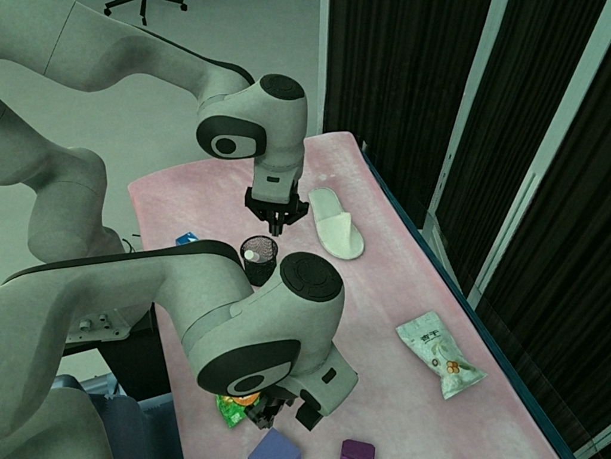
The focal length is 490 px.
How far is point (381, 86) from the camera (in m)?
1.620
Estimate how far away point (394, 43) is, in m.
1.508
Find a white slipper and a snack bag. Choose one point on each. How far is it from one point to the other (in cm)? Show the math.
White slipper: pixel (332, 239), depth: about 127.9 cm
Snack bag: pixel (419, 339), depth: about 107.0 cm
Difference in the image plane: about 28.2 cm
Depth difference = 127.9 - 107.0 = 20.9 cm
Total distance = sqrt(difference in the image plane^2 + depth difference^2) = sqrt(28.2^2 + 20.9^2) = 35.1 cm
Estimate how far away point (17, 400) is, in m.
0.345
